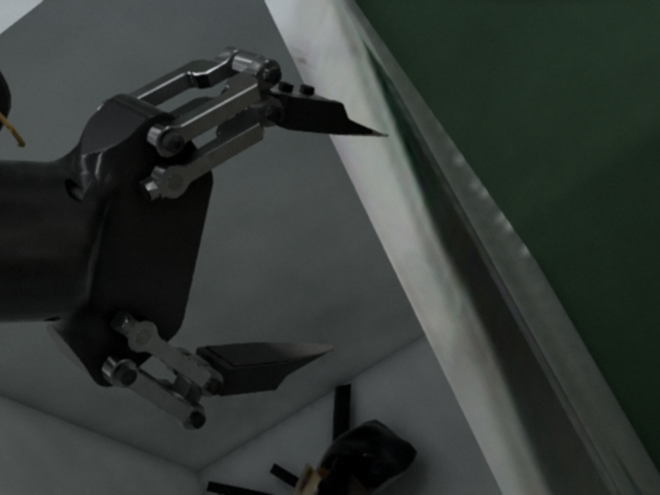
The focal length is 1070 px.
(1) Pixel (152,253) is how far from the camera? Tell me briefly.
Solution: 0.341 meters or so.
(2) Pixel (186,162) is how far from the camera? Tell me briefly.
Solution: 0.333 meters or so.
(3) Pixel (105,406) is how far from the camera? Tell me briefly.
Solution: 1.031 meters or so.
